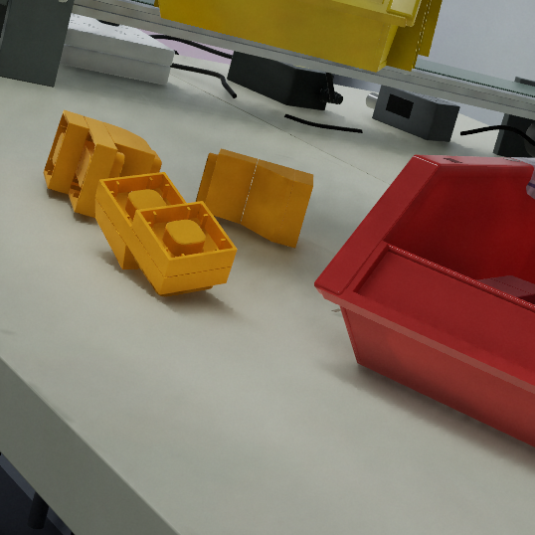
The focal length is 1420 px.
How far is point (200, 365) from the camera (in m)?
0.46
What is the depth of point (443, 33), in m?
1.48
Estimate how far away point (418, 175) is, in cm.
51.2
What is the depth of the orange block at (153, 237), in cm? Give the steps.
Actual size ~ 4.0 cm
Edges: (119, 262), (203, 202)
Size in pixels = sqrt((203 - 119)**2 + (262 - 202)**2) = 103 px
Depth = focal length * actual size / size in pixels = 1420 * 4.0 / 103 = 55.1 cm
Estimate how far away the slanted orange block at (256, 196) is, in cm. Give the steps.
Actual size ~ 5.4 cm
Edges: (201, 181), (306, 211)
Size in pixels = sqrt((306 - 201)**2 + (211 - 181)**2) = 109 px
Depth = focal length * actual size / size in pixels = 1420 * 5.4 / 109 = 70.3 cm
